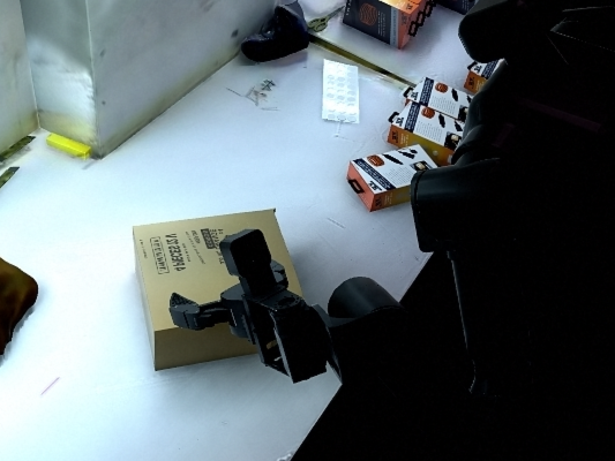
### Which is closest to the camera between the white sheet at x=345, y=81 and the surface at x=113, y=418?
the surface at x=113, y=418

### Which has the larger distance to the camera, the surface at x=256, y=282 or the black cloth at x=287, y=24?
the black cloth at x=287, y=24

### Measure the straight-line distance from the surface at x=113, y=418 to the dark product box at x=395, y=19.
approximately 1.2 metres

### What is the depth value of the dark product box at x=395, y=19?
approximately 1.9 metres

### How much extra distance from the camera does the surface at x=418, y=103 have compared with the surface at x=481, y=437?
approximately 0.8 metres

